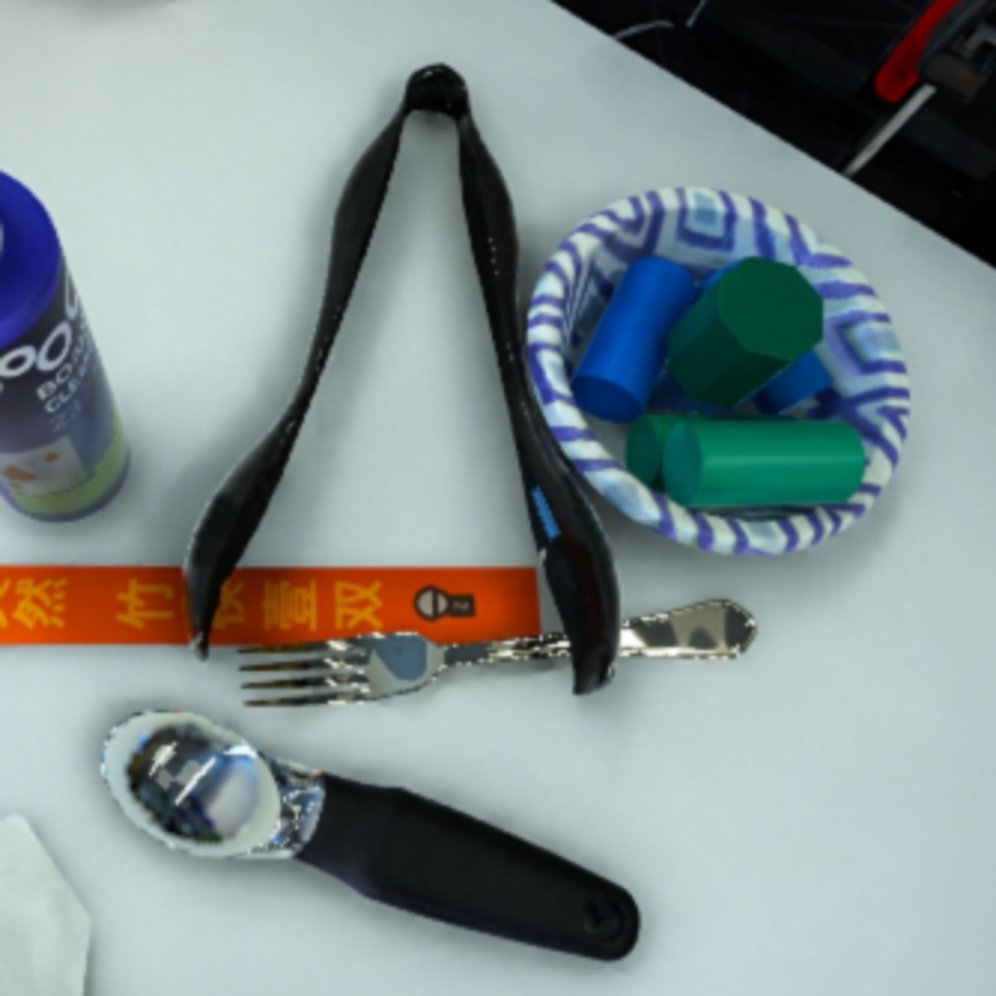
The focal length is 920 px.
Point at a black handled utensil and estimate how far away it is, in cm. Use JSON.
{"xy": [254, 803], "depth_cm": 29.6}
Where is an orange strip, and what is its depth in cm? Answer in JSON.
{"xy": [326, 594], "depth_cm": 33.2}
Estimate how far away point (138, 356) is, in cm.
35.6
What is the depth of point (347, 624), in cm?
33.0
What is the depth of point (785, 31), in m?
1.349
